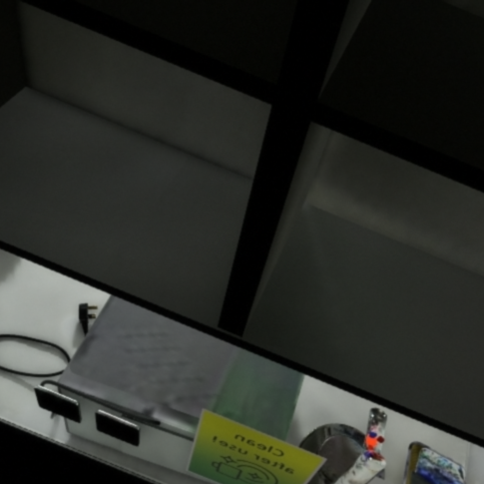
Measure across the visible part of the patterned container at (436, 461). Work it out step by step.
Physical size ≈ 11.6 cm
Opposite edges: (419, 452), (465, 476)
Size in pixels = √((465 - 419)² + (476 - 452)²) = 52 px
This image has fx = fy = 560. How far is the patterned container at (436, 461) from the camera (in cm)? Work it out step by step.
Depth = focal length · physical size / size in pixels = 560 · 11.6 / 52 = 124.9 cm
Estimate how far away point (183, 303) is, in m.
0.691
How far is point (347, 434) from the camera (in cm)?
138.1
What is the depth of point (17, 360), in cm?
128.9
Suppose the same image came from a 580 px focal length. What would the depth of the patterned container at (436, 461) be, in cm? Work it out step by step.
Depth = focal length · physical size / size in pixels = 580 · 11.6 / 52 = 129.4 cm
